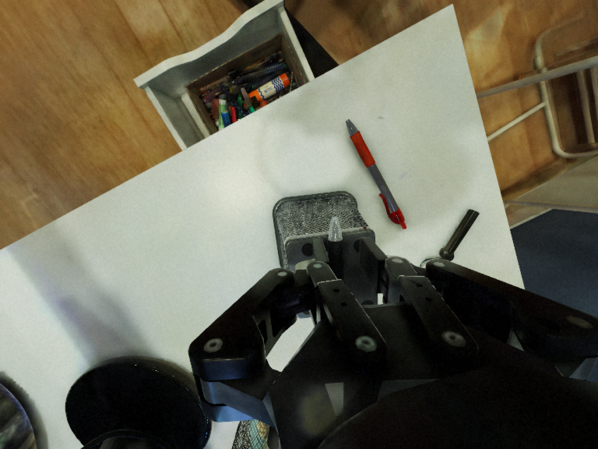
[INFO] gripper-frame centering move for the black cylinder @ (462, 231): right: 17.1 cm, down: 2.4 cm
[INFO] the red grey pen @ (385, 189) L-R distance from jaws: right: 7.0 cm
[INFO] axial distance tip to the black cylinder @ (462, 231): 10.9 cm
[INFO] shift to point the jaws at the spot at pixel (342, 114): right: 2.0 cm, up: 10.6 cm
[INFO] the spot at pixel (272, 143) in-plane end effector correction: left: 5.5 cm, up: 7.7 cm
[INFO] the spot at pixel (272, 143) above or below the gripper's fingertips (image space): above
